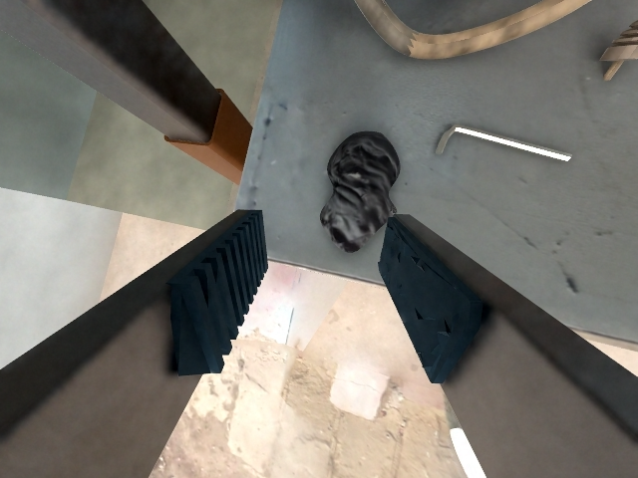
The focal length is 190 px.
**What's the depth to the black rag at (x=368, y=159)? Use a full sentence.**
In camera coordinates, the black rag at (x=368, y=159) has a depth of 199 millimeters.

**Please report the distance between the lens and the spot at (x=434, y=49). Use a full sentence.**
The spot at (x=434, y=49) appears at a camera distance of 214 millimeters.

**Of the two, the spot at (x=247, y=138) and the spot at (x=36, y=390), which one is farther back? Use a full sentence.**
Of the two, the spot at (x=247, y=138) and the spot at (x=36, y=390), the farther is the spot at (x=247, y=138).

**What's the camera's distance to the spot at (x=167, y=77)? Use a full sentence.**
The spot at (x=167, y=77) is at a depth of 329 millimeters.

**Find how much deeper the spot at (x=101, y=66) is than the spot at (x=355, y=144) in this image. Use a full sentence.**
The additional distance from the camera to the spot at (x=101, y=66), beyond the spot at (x=355, y=144), is 64 millimeters.

